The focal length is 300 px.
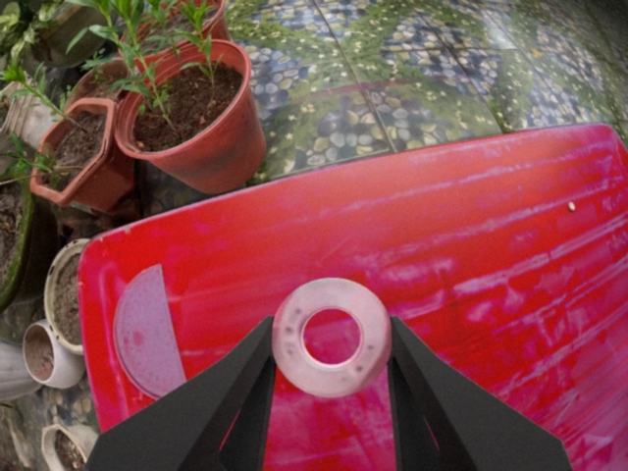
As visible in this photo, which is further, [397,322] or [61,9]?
[61,9]

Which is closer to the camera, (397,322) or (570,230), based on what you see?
(397,322)

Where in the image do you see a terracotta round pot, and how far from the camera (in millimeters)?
[228, 165], 653 millimeters

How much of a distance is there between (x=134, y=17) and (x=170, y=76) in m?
0.33

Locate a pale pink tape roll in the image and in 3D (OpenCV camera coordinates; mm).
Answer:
[319,377], at (2, 48, 96)

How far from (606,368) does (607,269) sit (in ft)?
0.30

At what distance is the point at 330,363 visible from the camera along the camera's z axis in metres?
0.19

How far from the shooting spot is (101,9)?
0.32m

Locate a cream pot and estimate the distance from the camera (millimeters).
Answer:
(60,264), 579 millimeters

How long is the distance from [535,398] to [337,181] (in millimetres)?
233

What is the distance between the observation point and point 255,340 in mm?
86

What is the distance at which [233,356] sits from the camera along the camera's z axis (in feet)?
0.25

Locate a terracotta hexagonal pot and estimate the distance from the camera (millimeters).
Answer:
(68, 177), 515 millimeters

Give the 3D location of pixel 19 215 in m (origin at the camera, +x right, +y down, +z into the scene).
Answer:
(-0.799, -0.055, 0.550)

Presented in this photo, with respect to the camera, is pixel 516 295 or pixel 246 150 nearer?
pixel 516 295

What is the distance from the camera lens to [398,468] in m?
0.07

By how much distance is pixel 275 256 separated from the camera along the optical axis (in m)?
0.21

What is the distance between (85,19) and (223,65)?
2.444 feet

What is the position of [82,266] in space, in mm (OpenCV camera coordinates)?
(-206, 28, 216)

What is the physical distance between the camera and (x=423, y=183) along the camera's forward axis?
22.1 centimetres

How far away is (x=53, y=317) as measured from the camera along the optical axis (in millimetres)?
543

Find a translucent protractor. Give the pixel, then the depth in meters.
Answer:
[149,317], 0.199 meters
